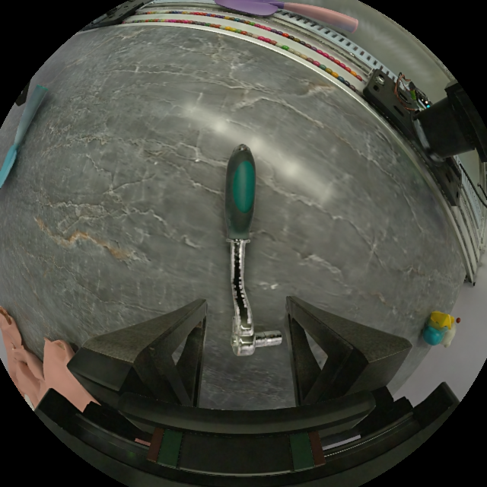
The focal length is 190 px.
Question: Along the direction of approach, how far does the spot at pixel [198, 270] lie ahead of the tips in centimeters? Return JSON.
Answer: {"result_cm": 3.0}

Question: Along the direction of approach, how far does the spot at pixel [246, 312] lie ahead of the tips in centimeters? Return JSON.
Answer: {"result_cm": 0.9}

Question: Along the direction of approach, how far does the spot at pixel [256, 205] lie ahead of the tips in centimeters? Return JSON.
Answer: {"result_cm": 4.1}

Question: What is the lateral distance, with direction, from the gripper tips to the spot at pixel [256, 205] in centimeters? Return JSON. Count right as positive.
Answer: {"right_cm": 0.7}

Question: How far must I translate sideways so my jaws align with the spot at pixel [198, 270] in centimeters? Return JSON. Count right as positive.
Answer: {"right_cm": -3.5}

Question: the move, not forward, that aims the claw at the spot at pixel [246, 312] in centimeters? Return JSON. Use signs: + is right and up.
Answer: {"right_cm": 0.0, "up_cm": -1.0}

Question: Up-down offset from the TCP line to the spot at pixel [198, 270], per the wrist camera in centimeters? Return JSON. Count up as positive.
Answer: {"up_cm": 1.1}

